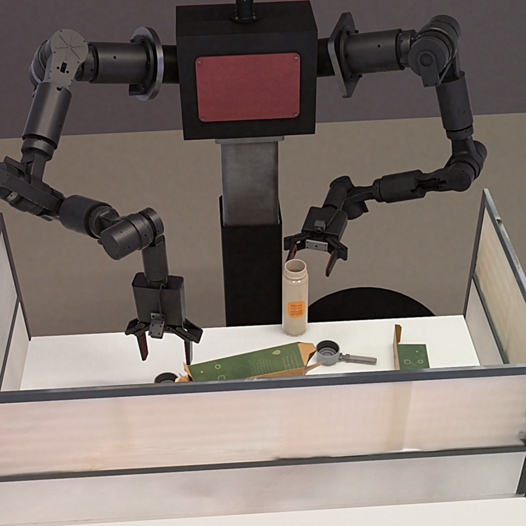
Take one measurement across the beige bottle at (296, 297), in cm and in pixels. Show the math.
Physical size ≈ 5.6 cm
Edge pixels: (282, 297), (307, 297)
Apparent size = 307 - 282 = 25 px
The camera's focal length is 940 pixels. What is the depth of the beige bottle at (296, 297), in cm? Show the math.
Depth = focal length * physical size / apparent size = 940 * 5.6 / 25 = 210.6 cm
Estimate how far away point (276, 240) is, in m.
2.427
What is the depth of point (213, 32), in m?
2.067
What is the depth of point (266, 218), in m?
2.393
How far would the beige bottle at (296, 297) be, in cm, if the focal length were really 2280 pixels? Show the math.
Depth = focal length * physical size / apparent size = 2280 * 5.6 / 25 = 510.7 cm
